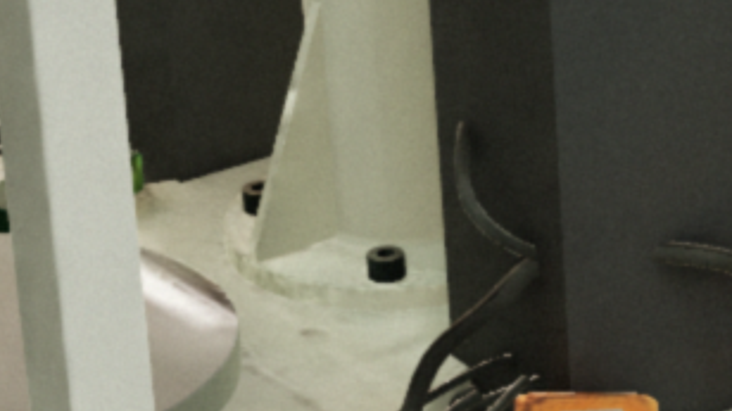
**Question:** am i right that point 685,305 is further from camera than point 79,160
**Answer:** Yep.

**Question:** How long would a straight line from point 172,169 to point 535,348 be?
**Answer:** 0.5 meters.

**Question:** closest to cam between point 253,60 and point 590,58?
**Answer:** Point 590,58.

